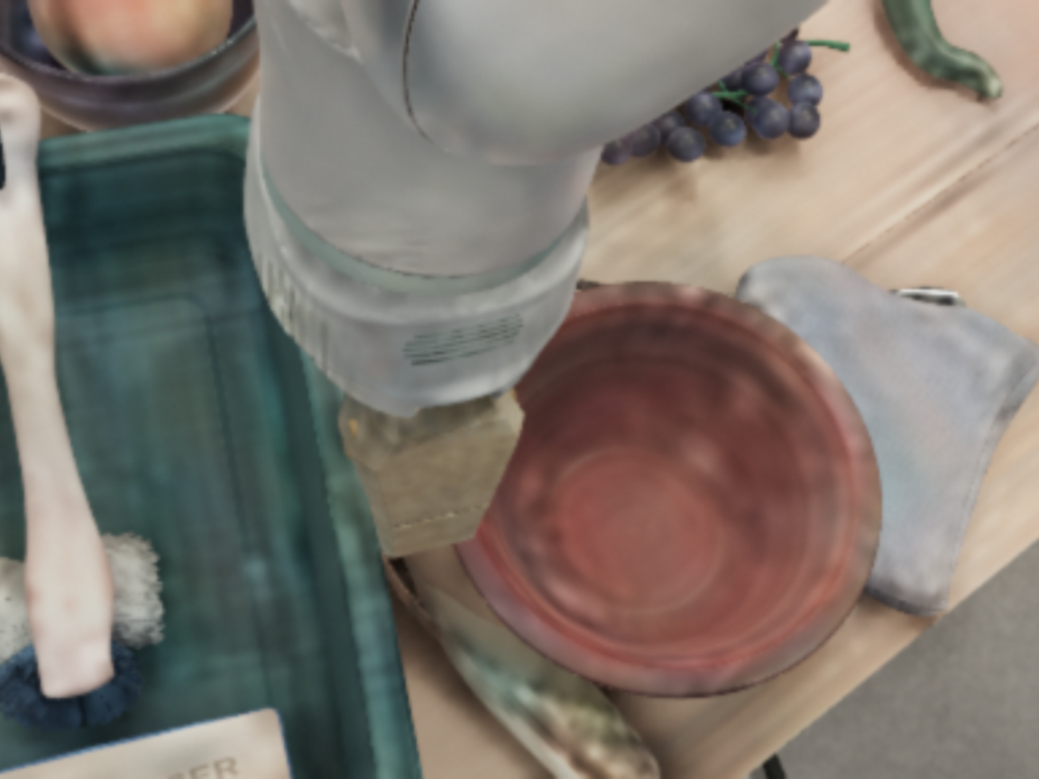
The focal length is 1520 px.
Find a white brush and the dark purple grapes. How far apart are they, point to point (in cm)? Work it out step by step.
White brush: at (79, 669), depth ~ 54.9 cm
Dark purple grapes: at (723, 131), depth ~ 68.9 cm
Difference in the image plane ~ 33.5 cm
Depth difference = 68.9 - 54.9 = 14.0 cm
Straight-line distance = sqrt(difference in the image plane**2 + depth difference**2) = sqrt(33.5**2 + 14.0**2) = 36.3 cm
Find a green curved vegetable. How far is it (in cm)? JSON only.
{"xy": [910, 36], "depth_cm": 72.4}
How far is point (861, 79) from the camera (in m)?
0.730
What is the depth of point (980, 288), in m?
0.691
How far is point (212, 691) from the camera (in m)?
0.590
